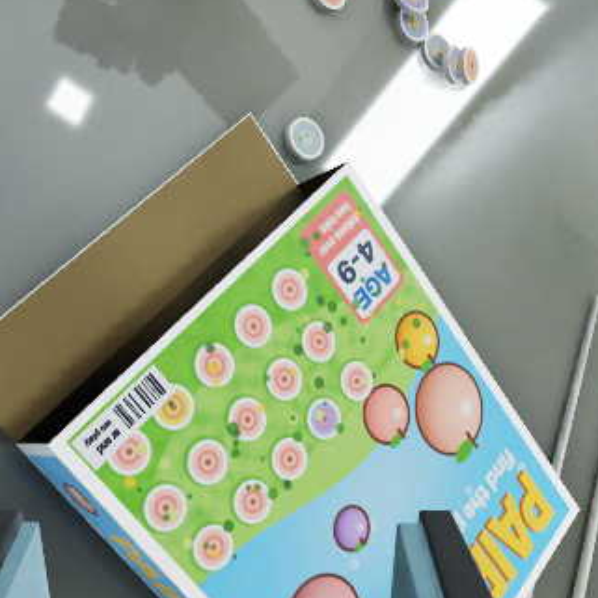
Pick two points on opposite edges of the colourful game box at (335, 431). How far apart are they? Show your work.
Real span ~ 15.4 cm
Endpoints: (158, 597), (455, 320)
Span in the image = sqrt((455 - 158)**2 + (597 - 320)**2) = 406 px
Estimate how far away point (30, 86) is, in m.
0.27
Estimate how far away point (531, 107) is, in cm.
40.5
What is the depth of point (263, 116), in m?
0.32
